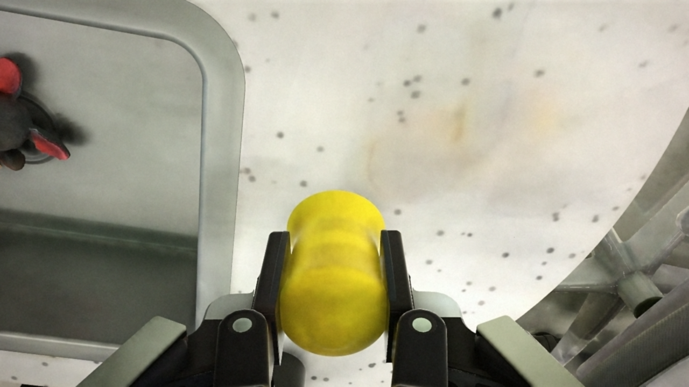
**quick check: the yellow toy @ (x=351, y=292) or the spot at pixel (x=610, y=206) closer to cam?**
the yellow toy @ (x=351, y=292)

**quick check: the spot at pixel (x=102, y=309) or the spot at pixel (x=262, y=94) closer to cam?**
the spot at pixel (x=262, y=94)

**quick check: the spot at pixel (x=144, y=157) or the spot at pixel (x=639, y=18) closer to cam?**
the spot at pixel (x=639, y=18)

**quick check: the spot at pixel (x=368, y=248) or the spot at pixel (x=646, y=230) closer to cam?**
the spot at pixel (x=368, y=248)

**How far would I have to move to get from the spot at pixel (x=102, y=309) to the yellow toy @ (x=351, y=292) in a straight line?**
approximately 0.189 metres

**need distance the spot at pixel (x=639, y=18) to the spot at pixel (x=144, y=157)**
approximately 0.239 metres

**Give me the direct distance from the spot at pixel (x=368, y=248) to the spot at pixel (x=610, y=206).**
approximately 0.118 metres

